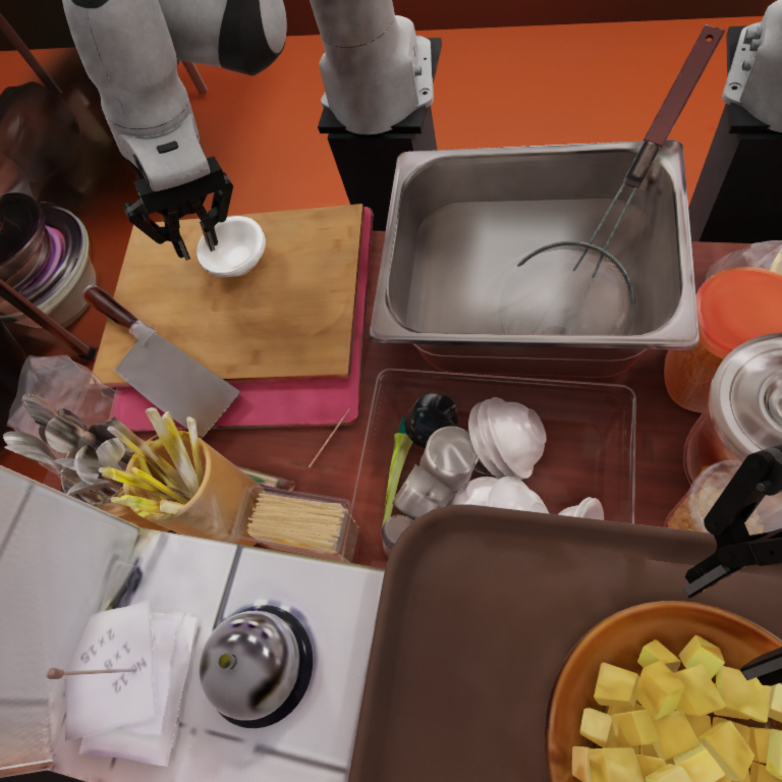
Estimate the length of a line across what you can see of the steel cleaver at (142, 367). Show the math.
Real span ≈ 7.6 cm
Endpoints: (130, 384), (164, 339)
Span in the image = √((164 - 130)² + (384 - 339)²) = 56 px
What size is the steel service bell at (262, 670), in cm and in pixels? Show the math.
Real span ≈ 9.0 cm
Endpoints: (217, 626), (297, 705)
Span in the image = √((297 - 217)² + (705 - 626)²) = 112 px
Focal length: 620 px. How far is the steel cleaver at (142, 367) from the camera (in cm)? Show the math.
Distance from the camera = focal length × real span / span in the image = 620 × 7.6 / 56 = 84.1 cm
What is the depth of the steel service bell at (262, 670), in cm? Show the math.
Distance from the camera = focal length × real span / span in the image = 620 × 9.0 / 112 = 49.8 cm
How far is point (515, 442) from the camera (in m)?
0.654
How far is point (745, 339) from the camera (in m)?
0.584
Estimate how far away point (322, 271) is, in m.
0.865
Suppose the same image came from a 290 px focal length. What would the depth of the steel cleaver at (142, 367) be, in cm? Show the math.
Distance from the camera = focal length × real span / span in the image = 290 × 7.6 / 56 = 39.4 cm
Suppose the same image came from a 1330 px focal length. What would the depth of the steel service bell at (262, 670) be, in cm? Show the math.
Distance from the camera = focal length × real span / span in the image = 1330 × 9.0 / 112 = 106.9 cm
